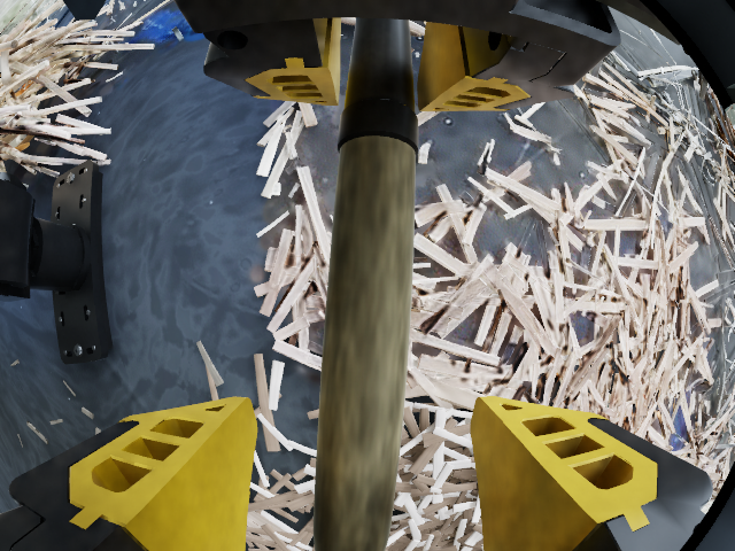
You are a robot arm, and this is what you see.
Question: Please tell me the depth of the wooden handled knife at [385, 175] as seen from the camera.
Answer: Approximately 95 millimeters.

Question: Between pixel [601, 172] and pixel [625, 434], which is nearer the lens?
Answer: Pixel [625, 434].

Question: Where along the depth axis is pixel [379, 372], counting from the camera?
Answer: Approximately 90 millimeters.

Question: For the log: distance between pixel [625, 434] and the wooden handled knife at [385, 175]?
Answer: Approximately 92 millimeters.

Question: Measure pixel [443, 69] to pixel [379, 372], straight line.
Answer: Approximately 84 millimeters.

Question: What margin of depth does pixel [99, 277] have over pixel [355, 541]?
Answer: Approximately 162 millimeters.

Question: If you stretched a string from pixel [355, 541] straight to pixel [129, 122], how long would it be?
Answer: Approximately 397 millimeters.

Question: Does pixel [129, 122] fall at a range of less than 500 millimeters from the camera? (yes/no)
Answer: Yes.

